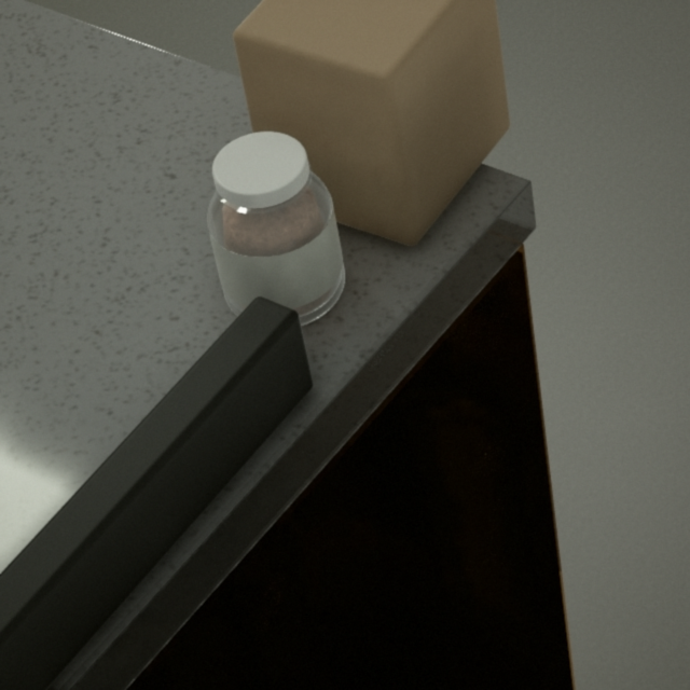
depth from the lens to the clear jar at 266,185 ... 1189mm.
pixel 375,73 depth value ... 1196mm.
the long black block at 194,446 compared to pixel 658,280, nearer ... The long black block at 194,446.
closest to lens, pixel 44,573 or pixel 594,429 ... Pixel 44,573.
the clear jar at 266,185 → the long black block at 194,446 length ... 132mm.
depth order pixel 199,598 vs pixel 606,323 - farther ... Pixel 606,323.
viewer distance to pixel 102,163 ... 1348mm.
